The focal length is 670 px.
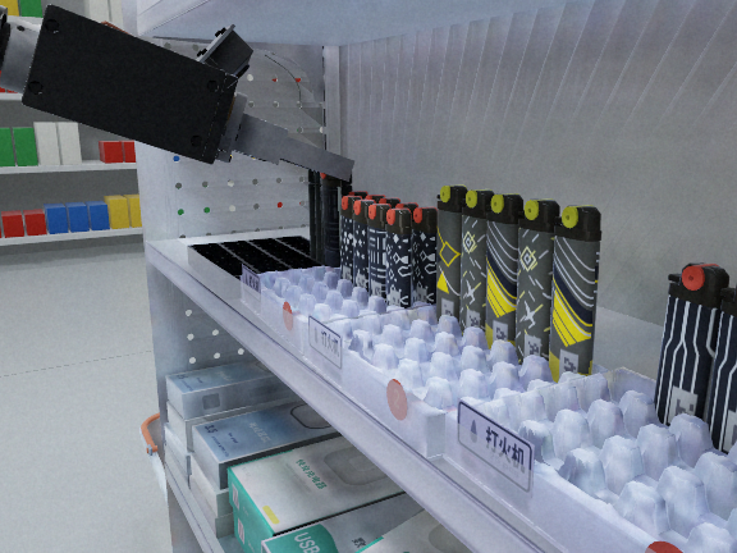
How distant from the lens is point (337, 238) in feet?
1.401

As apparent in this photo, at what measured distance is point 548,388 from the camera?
0.809 feet

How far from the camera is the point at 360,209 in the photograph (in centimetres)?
38.3

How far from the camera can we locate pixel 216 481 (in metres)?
0.547

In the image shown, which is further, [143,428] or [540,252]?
[143,428]

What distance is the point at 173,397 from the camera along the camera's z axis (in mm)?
645

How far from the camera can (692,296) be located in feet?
0.710

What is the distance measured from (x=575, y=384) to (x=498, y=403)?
4.0cm

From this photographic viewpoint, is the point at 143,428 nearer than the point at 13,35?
No

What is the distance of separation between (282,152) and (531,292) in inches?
7.23

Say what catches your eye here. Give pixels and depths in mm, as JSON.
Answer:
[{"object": "grey patterned cylinder", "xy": [477, 227], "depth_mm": 307}]

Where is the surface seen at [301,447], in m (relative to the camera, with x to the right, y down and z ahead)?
(-0.056, 0.143, 0.561)

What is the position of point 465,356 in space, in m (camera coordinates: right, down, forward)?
(0.042, 0.034, 0.285)

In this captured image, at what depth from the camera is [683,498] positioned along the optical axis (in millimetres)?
180

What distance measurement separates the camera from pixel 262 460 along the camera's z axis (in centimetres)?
54.2

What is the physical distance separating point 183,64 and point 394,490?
1.088 ft

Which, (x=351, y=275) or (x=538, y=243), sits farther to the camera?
(x=351, y=275)

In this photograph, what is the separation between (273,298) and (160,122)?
0.110 m
